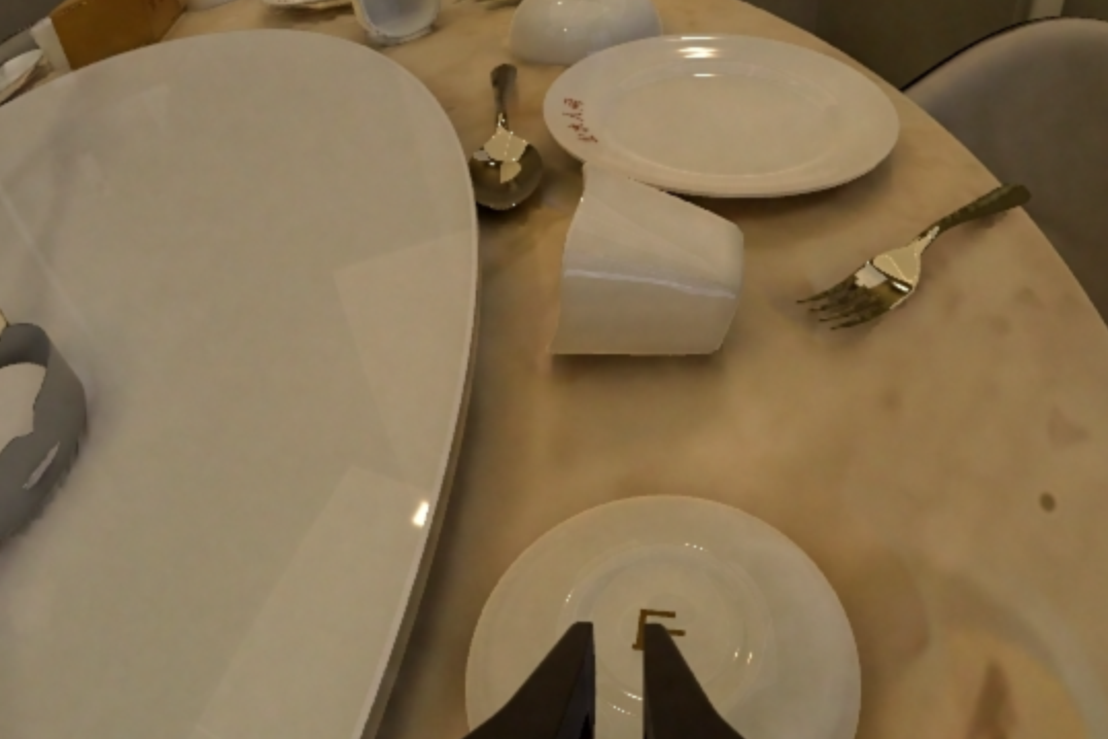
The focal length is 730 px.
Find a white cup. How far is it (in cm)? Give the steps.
Position in the image: (670, 289)
Endpoints: (562, 256), (743, 286)
Size in the image = √((743 - 562)² + (286 - 256)²) = 183 px
Physical size ≈ 6.6 cm
Distance from the camera = focal length · physical size / size in the image = 730 · 6.6 / 183 = 26.3 cm
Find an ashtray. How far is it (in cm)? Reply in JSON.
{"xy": [7, 392], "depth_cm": 22.6}
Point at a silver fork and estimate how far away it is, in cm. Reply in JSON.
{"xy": [888, 287], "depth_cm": 31.1}
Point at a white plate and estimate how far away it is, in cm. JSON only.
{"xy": [760, 110], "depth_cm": 40.8}
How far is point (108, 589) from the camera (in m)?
0.195
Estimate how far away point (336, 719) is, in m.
0.172
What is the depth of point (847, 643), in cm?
18.6
